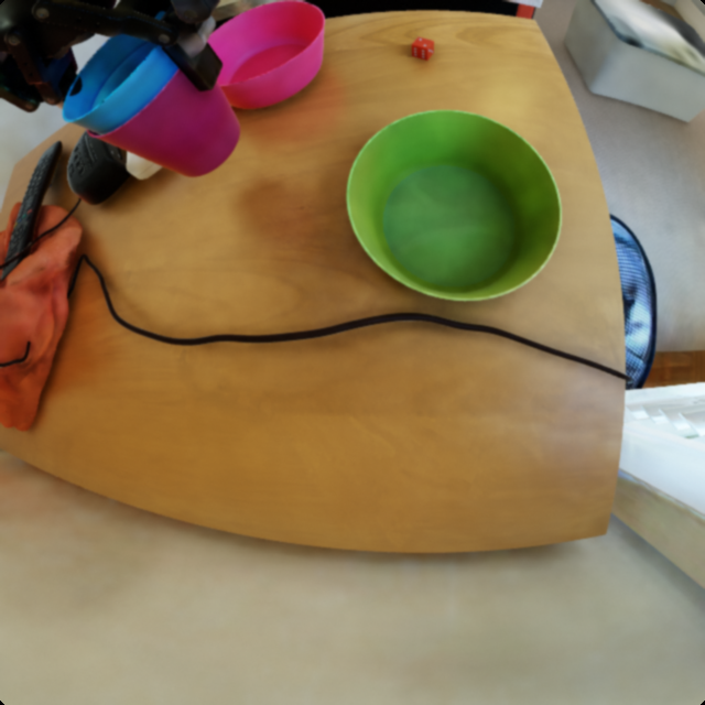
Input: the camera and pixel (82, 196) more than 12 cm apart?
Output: yes
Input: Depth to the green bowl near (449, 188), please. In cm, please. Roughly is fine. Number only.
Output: 20
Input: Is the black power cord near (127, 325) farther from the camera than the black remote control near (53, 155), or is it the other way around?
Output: black remote control
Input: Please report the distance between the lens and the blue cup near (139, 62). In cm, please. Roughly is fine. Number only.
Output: 12
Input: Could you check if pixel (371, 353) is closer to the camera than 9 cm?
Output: no
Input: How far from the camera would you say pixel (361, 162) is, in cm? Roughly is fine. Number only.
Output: 18
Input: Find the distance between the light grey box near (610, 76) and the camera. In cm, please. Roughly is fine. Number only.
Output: 71
